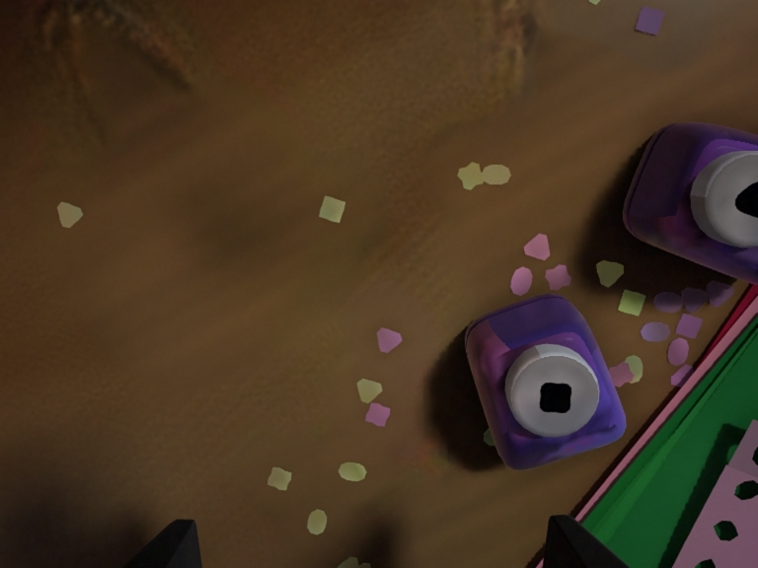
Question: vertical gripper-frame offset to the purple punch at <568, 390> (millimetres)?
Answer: up: 11 millimetres

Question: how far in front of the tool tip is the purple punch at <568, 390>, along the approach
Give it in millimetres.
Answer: around 24 millimetres

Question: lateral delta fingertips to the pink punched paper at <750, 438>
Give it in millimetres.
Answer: right: 76 millimetres

